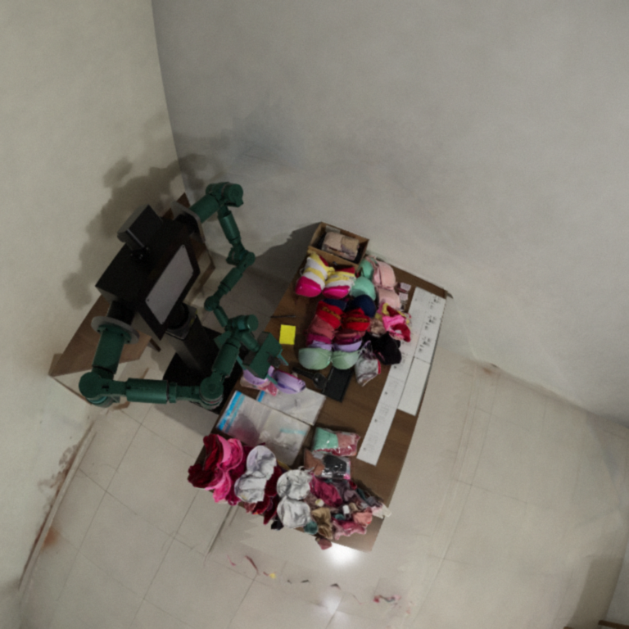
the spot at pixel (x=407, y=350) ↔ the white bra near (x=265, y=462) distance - 0.93 m.
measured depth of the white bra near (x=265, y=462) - 1.21 m.
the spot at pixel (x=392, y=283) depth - 1.83 m.
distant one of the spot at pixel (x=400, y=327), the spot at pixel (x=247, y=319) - The spot at pixel (x=400, y=327).
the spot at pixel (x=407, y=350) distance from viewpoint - 1.68 m.
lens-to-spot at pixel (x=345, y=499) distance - 1.25 m.
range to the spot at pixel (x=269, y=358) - 1.17 m.
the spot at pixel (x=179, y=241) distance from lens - 0.98 m.
